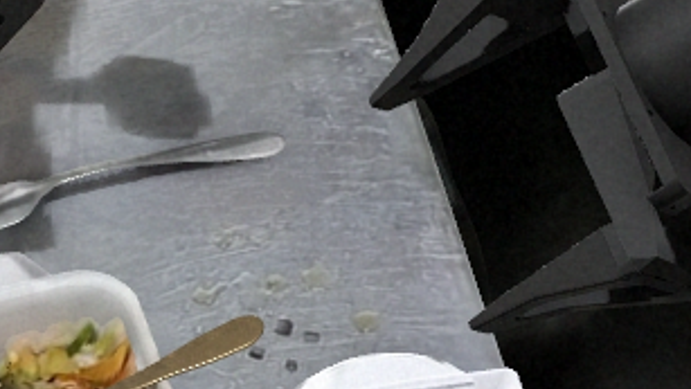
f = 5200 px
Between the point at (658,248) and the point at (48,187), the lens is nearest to the point at (658,248).
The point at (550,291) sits 1.8 metres from the camera.
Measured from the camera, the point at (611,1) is 1.8 metres away.
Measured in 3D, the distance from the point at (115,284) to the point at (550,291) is 0.5 metres.
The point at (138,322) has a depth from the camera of 2.3 metres.
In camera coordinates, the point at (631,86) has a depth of 1.8 metres.
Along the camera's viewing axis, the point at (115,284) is 2.3 metres out.
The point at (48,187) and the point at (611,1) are 0.7 metres apart.
